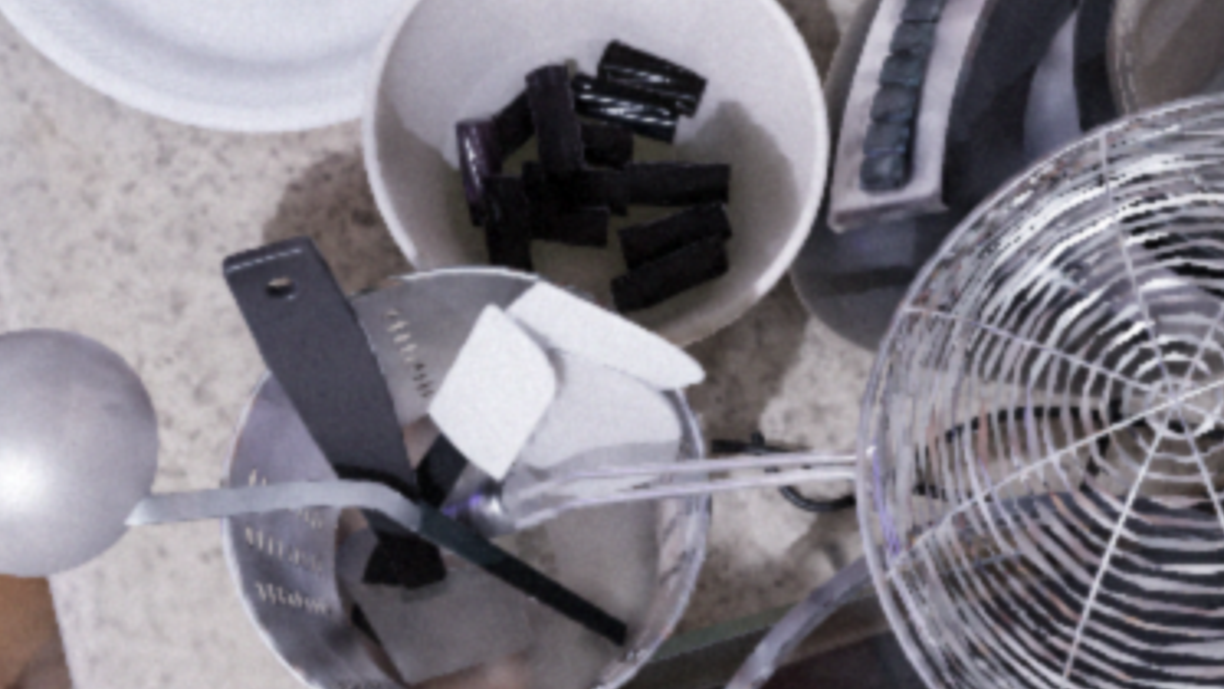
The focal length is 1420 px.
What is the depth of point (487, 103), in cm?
53.3
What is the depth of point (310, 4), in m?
0.546
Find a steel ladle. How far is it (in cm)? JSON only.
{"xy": [24, 405], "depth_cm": 30.9}
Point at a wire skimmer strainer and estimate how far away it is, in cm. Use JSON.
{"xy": [493, 520], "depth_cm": 41.6}
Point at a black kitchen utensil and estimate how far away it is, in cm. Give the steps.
Position in the image: (316, 323)
Endpoints: (285, 396), (373, 352)
Size in the image = √((373 − 285)² + (396 − 352)²) = 98 px
Actual size ≈ 2.4 cm
Distance from the camera = focal length × actual size / size in the image = 1420 × 2.4 / 98 = 34.8 cm
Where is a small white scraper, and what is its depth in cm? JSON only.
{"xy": [477, 401], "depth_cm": 37.3}
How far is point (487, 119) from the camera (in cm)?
51.8
